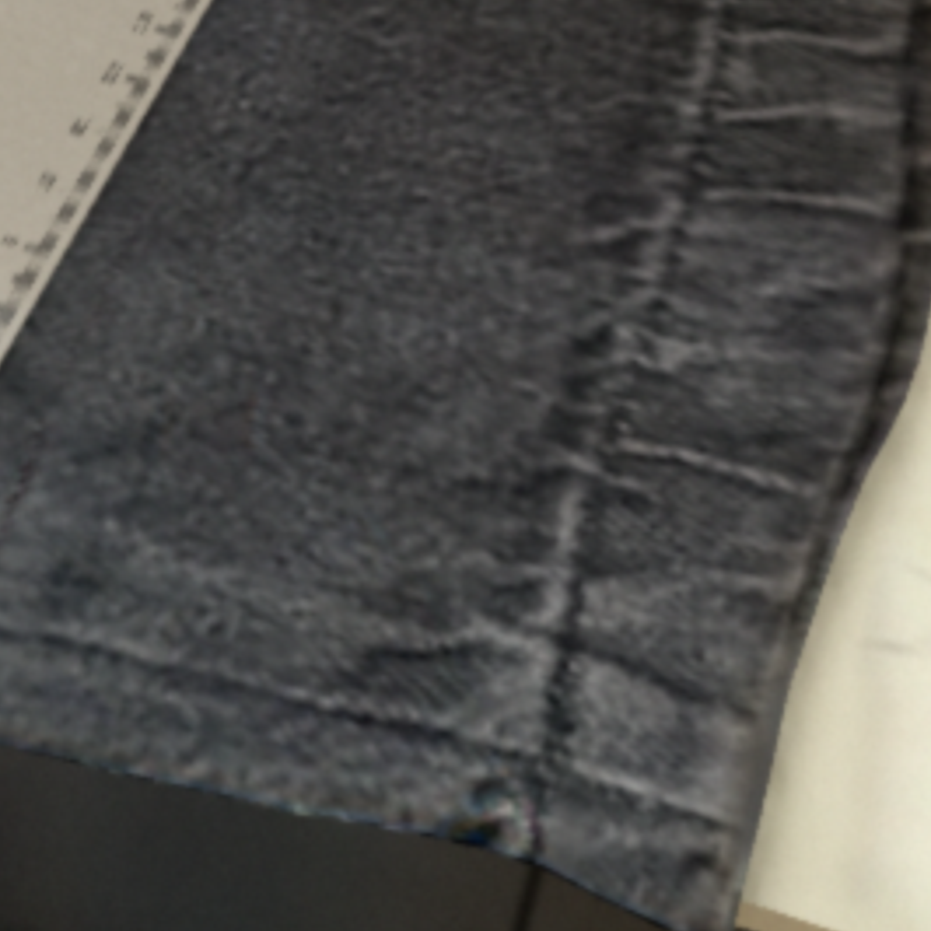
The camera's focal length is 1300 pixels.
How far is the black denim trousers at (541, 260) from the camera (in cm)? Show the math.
True span ≈ 11.0 cm
Endpoints: (123, 154), (920, 357)
Span in pixels = √((920 − 123)² + (357 − 154)²) = 822 px
Depth = focal length × true span ÷ span in pixels = 1300 × 11.0 ÷ 822 = 17.4 cm
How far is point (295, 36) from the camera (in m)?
0.188
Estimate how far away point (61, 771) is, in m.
0.877
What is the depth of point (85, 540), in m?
0.156
